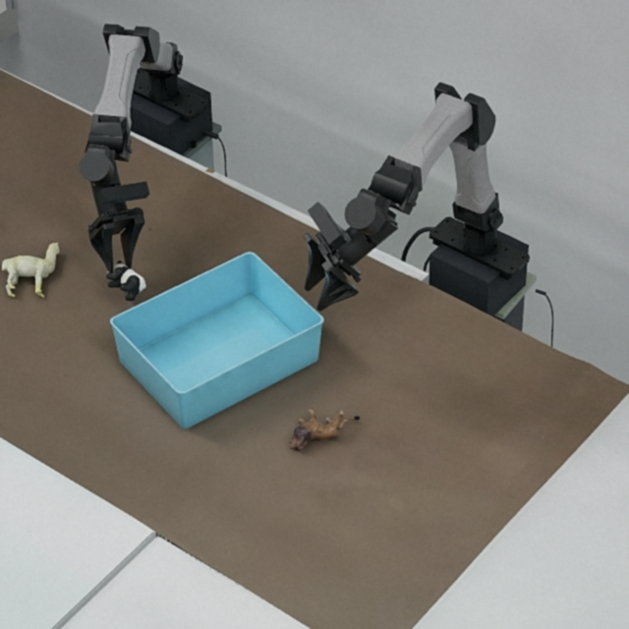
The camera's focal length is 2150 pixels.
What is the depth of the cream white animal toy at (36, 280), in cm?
430.0
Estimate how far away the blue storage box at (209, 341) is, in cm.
400.6
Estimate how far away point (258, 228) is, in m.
4.28
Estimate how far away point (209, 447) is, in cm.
385.0
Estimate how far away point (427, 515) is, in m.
3.73
